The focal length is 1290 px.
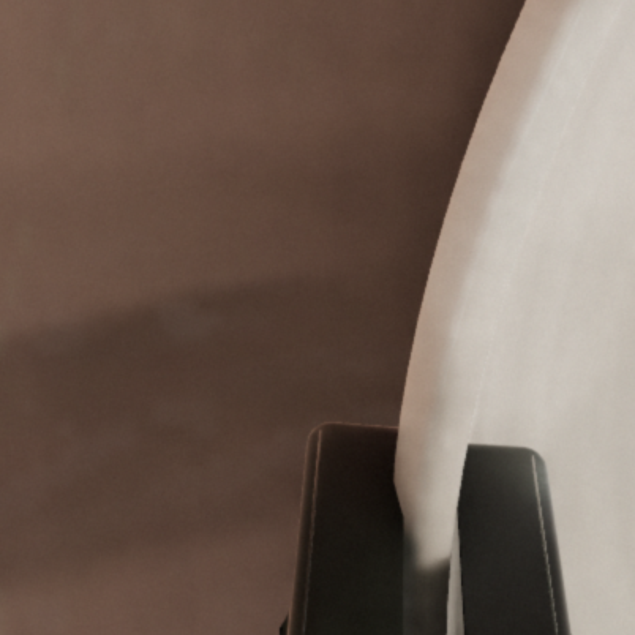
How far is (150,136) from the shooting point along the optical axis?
0.130 m

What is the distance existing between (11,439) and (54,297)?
1.8 centimetres

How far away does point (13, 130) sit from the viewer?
0.125 meters

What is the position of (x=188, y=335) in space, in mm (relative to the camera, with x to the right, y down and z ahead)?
(-14, 2, 143)

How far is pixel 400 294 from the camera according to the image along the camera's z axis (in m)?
0.151

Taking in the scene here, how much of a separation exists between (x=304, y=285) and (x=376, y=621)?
69mm

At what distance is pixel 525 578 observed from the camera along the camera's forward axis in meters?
0.087

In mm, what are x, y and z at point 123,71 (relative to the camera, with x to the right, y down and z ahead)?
(-19, -24, 126)

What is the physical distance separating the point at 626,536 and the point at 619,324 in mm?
25

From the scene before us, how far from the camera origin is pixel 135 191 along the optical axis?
133mm

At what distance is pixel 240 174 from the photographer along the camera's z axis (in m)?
0.136

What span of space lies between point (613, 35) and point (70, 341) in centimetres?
6.7

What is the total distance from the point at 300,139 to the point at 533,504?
56 millimetres

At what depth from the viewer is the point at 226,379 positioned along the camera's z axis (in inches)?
5.84

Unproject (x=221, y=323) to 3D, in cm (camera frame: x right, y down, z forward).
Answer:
(-1.1, 0.1, 14.4)

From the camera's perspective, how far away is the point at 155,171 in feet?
0.434

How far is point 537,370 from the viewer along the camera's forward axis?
0.114 m
